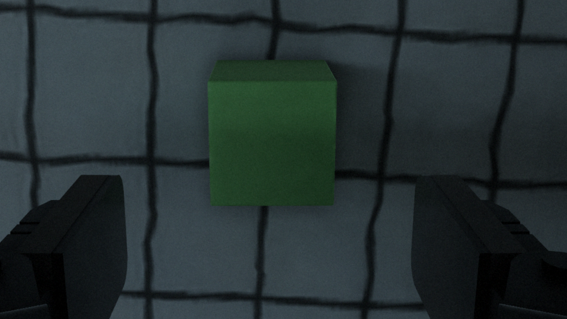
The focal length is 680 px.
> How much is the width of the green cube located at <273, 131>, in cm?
Around 3.4 centimetres
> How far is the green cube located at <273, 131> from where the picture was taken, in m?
Around 0.185 metres
